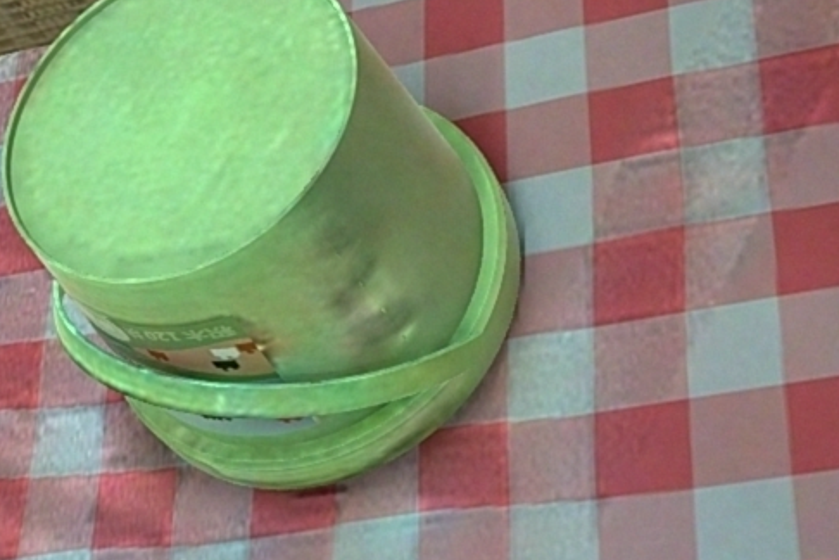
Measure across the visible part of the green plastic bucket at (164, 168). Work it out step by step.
Real size ≈ 13.0 cm
Edge pixels: (53, 290), (427, 115)
Size in pixels = √((427 - 53)² + (290 - 115)²) = 413 px
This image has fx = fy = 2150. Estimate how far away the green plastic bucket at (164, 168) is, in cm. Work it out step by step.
Distance = focal length · real size / size in pixels = 2150 · 13.0 / 413 = 67.7 cm
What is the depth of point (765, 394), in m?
0.662
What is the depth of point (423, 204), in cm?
67.2
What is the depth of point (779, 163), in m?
0.704
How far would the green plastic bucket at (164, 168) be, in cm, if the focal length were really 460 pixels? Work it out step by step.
Distance = focal length · real size / size in pixels = 460 · 13.0 / 413 = 14.5 cm
